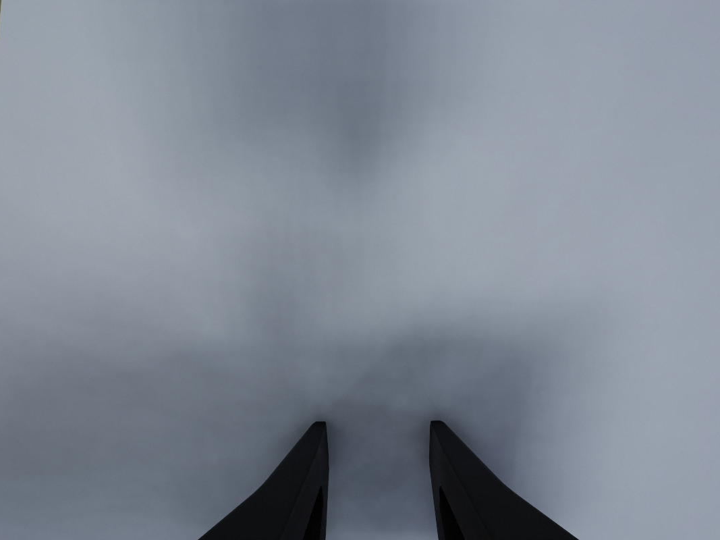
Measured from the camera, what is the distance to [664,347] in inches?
3.87

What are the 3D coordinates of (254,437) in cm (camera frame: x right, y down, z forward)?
(-2.7, 4.3, 10.8)

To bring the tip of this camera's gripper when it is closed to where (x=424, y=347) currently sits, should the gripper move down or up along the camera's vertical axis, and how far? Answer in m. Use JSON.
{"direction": "up", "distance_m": 0.026}

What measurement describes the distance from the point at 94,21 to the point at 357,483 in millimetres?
117

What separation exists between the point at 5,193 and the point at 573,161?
0.11 m

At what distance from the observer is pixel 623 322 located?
0.10m

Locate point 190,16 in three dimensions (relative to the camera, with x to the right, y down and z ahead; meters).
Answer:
(-0.029, -0.044, 0.074)

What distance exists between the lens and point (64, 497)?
0.376 feet

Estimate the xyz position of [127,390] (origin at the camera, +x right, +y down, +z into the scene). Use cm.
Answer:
(-5.6, 2.9, 10.2)

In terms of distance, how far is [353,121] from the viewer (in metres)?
0.08

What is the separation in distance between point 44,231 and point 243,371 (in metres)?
0.05

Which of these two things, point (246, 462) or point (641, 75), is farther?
point (246, 462)

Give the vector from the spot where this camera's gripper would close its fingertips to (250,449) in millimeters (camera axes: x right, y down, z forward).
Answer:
(-33, 3, 0)

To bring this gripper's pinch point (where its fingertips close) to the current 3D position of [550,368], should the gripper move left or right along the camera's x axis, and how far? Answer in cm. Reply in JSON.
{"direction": "right", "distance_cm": 4.0}

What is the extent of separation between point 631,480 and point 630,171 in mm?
82

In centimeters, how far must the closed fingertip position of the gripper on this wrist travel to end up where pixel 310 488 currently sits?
3.2

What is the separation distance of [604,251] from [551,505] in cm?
7.3

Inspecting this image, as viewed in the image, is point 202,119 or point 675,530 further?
point 675,530

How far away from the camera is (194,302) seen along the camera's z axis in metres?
0.09

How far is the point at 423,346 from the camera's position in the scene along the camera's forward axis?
0.323ft

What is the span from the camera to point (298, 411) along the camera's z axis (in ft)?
0.34

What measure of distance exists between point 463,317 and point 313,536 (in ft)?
0.19

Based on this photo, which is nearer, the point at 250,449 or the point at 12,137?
the point at 12,137

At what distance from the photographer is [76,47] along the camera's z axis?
0.246 feet

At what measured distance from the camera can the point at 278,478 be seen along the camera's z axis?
7.6 centimetres
